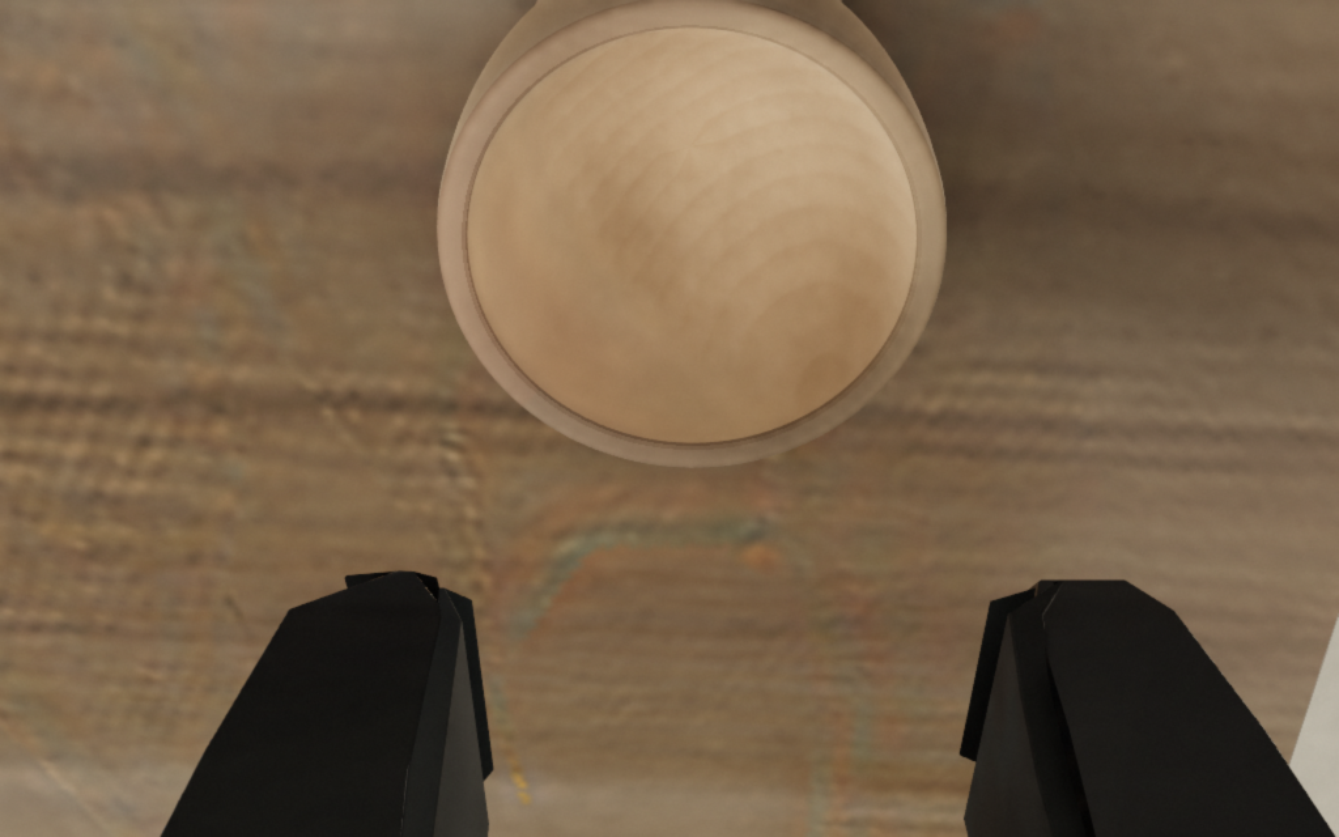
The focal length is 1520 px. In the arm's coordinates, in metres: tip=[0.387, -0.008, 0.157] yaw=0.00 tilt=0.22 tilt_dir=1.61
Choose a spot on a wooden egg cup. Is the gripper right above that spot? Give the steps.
Wooden egg cup: at (679, 217)
Where the gripper would land: (712, 304)
Offset right in the picture ≈ -0.004 m
Offset up in the picture ≈ 0.007 m
Picture right, in the arm's axes = (cos(yaw), sin(yaw)) = (cos(0.00), sin(0.00)) = (1.000, 0.000)
Picture up, in the arm's axes = (-sin(yaw), cos(yaw)) = (0.000, 1.000)
Move = offset right × picture right + offset up × picture up = -0.004 × (1.000, 0.000) + 0.007 × (0.000, 1.000) = (-0.004, 0.007) m
New position = tip + move = (0.387, -0.008) + (-0.004, 0.007) = (0.383, -0.001) m
Distance to move = √((-0.004)² + 0.007²) = 0.008 m
Lined up (within 0.02 m)? 0.008 < 0.02, so yes
